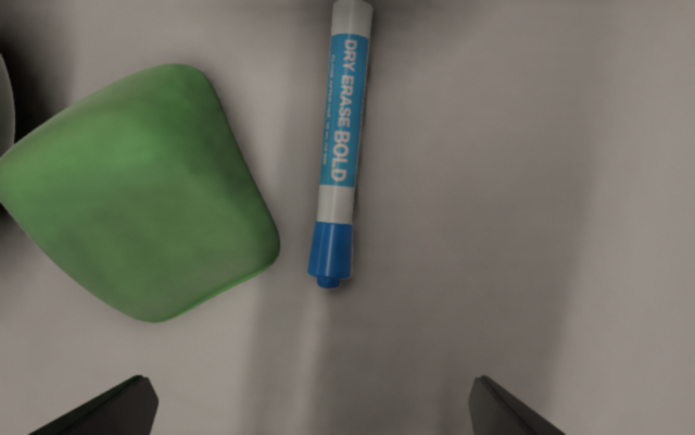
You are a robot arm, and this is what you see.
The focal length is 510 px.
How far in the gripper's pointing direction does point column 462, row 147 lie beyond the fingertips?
~0.127m.

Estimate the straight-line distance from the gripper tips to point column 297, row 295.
~0.119m.

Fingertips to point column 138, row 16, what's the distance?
~0.204m.

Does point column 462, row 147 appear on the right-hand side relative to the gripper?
Yes.

